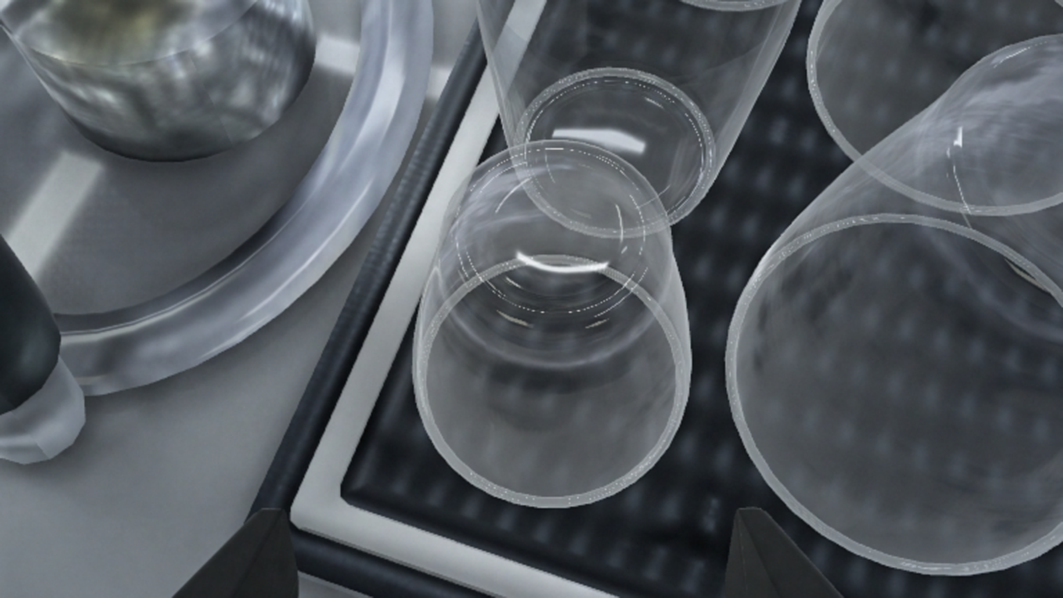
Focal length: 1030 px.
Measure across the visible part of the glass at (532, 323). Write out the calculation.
Physical span ≈ 4.5 cm
Edge pixels: (415, 323), (688, 323)
Apparent span = 688 - 415 = 273 px
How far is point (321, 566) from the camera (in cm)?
18.5
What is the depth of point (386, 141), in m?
0.226
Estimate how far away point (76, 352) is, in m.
0.204
